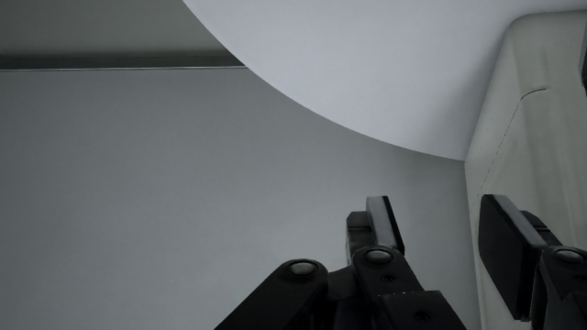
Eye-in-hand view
Looking at the wrist camera feed, what's the up/down separation between the spot at pixel <325, 31> and the gripper's pointing line? (in m) In the gripper frame, the vertical correction needed to align with the spot at pixel <325, 31> is 0.040 metres up.
How far to the side of the end effector does the spot at pixel <325, 31> lie? (in m) For the fingers to line up with the spot at pixel <325, 31>, the hand should shift 0.027 metres left.
Report fingertip-to-spot at pixel <189, 0> range. (in m) From the end effector fingertips to the spot at pixel <189, 0> it is 0.290 metres.
What distance is the spot at pixel <267, 55> from the camera at? (in m) The spot at pixel <267, 55> has a depth from the camera of 0.450 metres.
Report the distance the spot at pixel <325, 31> lies ahead of the fingertips along the gripper's heading. (in m) The along-axis distance from the fingertips to the spot at pixel <325, 31> works out to 0.277 metres.
How much should the hand move in the plane at right angles to the fingers to point right at the spot at pixel <267, 55>? (in m) Lining the jaws up with the spot at pixel <267, 55> requires a translation of 0.077 metres left and 0.018 metres up.
